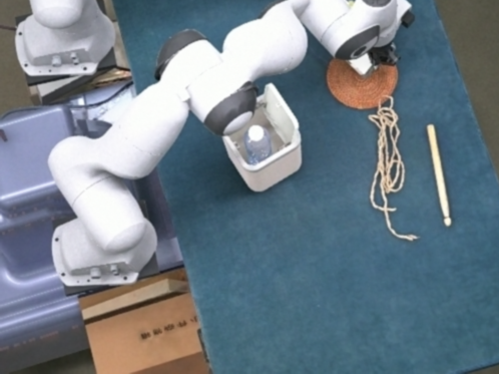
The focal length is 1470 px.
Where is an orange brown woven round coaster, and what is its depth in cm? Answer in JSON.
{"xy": [368, 89], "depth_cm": 330.8}
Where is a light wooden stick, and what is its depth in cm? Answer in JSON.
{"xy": [434, 145], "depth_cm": 325.1}
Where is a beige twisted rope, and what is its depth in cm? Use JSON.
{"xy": [383, 182], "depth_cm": 323.2}
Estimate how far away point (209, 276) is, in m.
3.160
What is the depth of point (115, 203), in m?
2.801
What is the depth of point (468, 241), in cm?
319.4
